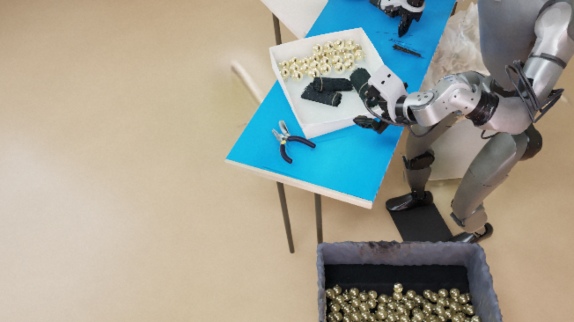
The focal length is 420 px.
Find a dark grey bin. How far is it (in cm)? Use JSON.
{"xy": [372, 253], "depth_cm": 143.4}
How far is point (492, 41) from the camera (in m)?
0.963
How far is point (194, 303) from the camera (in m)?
1.653
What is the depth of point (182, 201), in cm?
192.5
